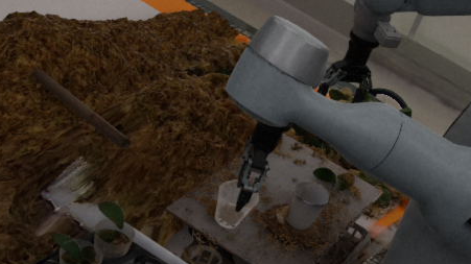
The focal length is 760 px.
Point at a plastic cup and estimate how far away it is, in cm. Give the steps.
Position in the image: (226, 195)
Endpoints: (218, 191), (246, 215)
Apparent size = √((246 − 218)² + (215 − 191)²) = 37 px
Actual size ≈ 7.0 cm
Depth = focal length × actual size ÷ apparent size = 760 × 7.0 ÷ 37 = 143.8 cm
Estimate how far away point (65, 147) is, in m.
1.501
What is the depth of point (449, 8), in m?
1.552
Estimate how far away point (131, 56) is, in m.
1.853
